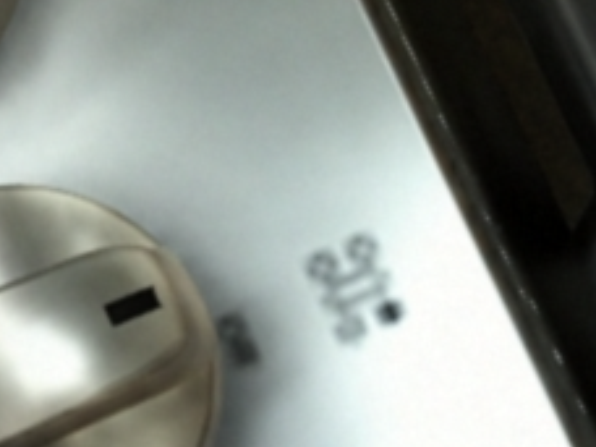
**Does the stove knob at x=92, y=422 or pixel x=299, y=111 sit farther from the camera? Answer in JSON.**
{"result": "pixel x=299, y=111"}

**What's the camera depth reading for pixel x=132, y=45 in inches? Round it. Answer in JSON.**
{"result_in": 8}

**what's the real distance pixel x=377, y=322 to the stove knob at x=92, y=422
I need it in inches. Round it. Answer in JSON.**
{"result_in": 2}

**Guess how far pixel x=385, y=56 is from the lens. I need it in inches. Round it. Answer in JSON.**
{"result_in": 8}

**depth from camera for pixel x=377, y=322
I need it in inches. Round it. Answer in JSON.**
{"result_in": 8}

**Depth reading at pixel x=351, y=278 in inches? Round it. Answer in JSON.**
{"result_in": 8}

